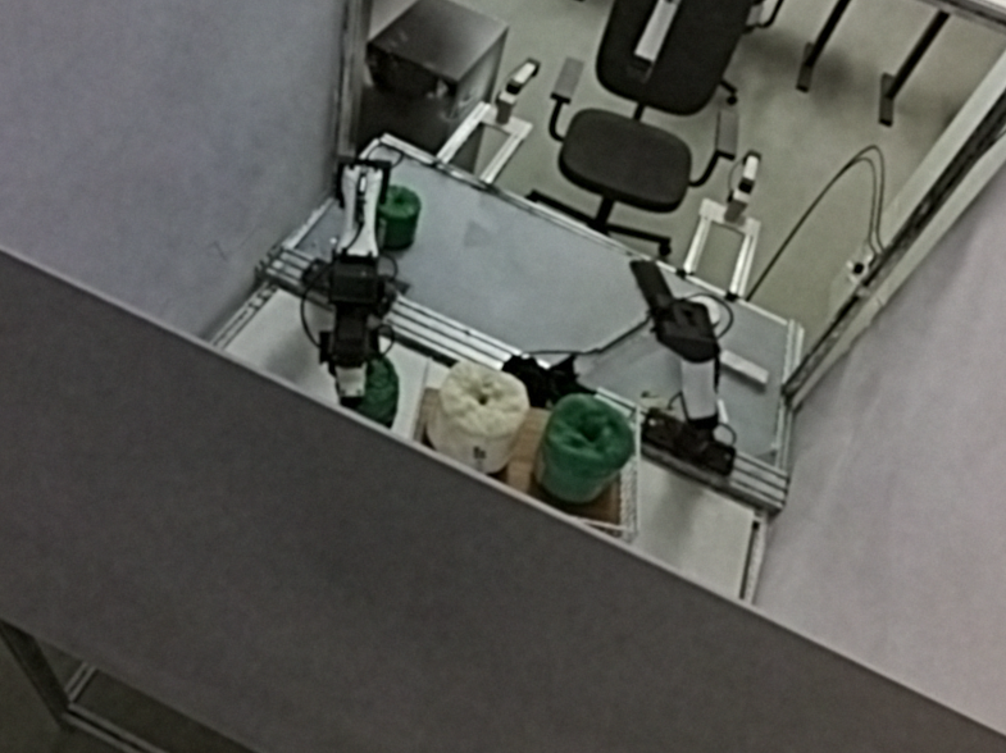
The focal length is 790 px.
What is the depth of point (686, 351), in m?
1.347
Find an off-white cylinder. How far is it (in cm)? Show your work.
Pixel: (479, 412)
Opposite edges: (435, 399), (520, 434)
Apparent size = sqrt((520 - 435)^2 + (434 - 399)^2) = 92 px
True size: about 11.9 cm
Depth = focal length * true size / apparent size = 790 * 11.9 / 92 = 102.2 cm
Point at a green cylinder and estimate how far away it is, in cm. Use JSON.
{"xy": [570, 450], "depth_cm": 98.1}
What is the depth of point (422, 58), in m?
2.470
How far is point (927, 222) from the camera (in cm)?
145.9
